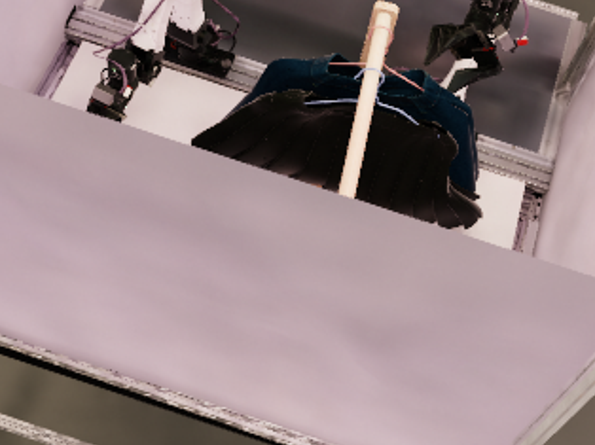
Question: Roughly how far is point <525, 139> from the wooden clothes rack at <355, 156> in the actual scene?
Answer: Around 2.9 feet.

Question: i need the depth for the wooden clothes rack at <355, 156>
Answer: That's 5.8 feet.

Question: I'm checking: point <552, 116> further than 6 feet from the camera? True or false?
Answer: True.

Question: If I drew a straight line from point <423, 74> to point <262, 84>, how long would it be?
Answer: That's roughly 1.1 feet.

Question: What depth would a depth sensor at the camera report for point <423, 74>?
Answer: The camera is 6.8 feet from point <423, 74>.

